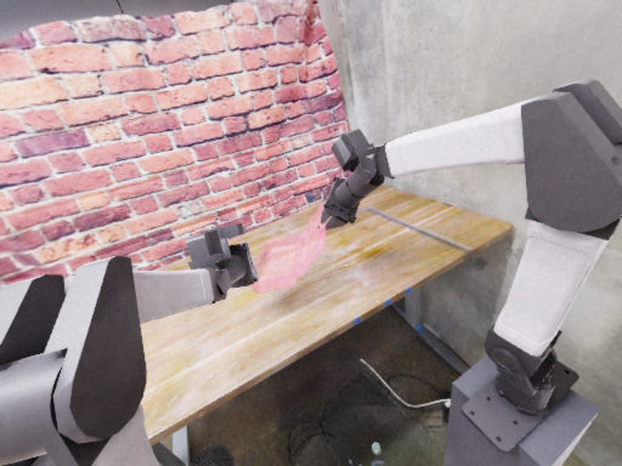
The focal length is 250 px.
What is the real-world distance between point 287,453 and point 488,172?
1.426m

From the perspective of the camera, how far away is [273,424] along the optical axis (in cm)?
123.7

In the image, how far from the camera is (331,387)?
1.327 metres

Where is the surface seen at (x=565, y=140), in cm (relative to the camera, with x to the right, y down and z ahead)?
(21.1, -7.7, 20.4)

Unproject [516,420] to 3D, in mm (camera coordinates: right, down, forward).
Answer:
(318, 290, 379)

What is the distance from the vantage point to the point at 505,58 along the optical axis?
67.0 cm

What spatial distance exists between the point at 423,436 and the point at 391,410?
0.152m

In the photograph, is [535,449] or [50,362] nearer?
[50,362]

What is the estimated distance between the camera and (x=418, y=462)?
3.282 ft

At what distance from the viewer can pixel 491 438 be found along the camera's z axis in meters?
0.368

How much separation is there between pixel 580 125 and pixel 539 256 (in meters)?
0.143

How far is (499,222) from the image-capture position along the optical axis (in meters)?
0.823

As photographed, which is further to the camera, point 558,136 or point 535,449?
point 535,449

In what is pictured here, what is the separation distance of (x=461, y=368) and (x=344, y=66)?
1.644 m

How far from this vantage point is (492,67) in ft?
2.308

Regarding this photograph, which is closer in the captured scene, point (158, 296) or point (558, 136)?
point (558, 136)

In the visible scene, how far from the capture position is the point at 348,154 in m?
0.480
